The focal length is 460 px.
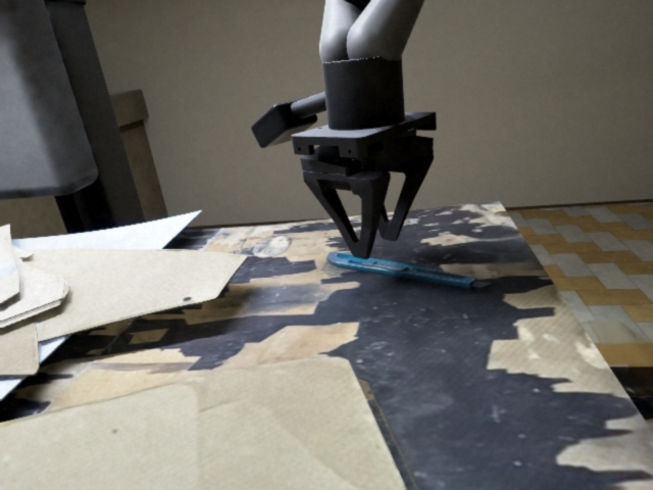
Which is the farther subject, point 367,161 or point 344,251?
point 344,251

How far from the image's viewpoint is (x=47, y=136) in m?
0.656

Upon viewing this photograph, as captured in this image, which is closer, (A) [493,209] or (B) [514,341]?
(B) [514,341]

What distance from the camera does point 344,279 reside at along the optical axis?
0.389m

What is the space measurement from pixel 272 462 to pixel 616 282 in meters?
2.014

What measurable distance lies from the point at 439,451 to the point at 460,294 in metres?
0.144

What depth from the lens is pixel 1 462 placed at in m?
0.223

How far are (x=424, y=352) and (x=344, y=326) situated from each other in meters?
0.064

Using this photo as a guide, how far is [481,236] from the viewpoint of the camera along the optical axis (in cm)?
42.4

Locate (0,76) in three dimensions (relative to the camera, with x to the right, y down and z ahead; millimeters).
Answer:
(-443, -229, 624)

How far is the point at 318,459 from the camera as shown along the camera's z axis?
20.5 centimetres

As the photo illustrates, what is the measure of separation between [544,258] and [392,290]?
1.965 m

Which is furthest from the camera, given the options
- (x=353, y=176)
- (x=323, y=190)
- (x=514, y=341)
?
(x=323, y=190)

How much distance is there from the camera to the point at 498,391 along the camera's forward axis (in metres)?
0.242

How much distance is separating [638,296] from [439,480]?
1.897 meters

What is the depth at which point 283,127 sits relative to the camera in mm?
370

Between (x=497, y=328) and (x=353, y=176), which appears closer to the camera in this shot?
(x=497, y=328)

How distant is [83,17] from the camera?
784 mm

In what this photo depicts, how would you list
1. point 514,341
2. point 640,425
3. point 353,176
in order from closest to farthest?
point 640,425 < point 514,341 < point 353,176

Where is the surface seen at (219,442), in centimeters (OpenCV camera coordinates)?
(-5.1, 9.5, 22.0)

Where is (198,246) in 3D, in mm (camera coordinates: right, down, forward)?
(-143, 2, 512)

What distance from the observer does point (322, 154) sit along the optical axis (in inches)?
13.39

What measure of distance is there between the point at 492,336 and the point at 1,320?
35.3 centimetres
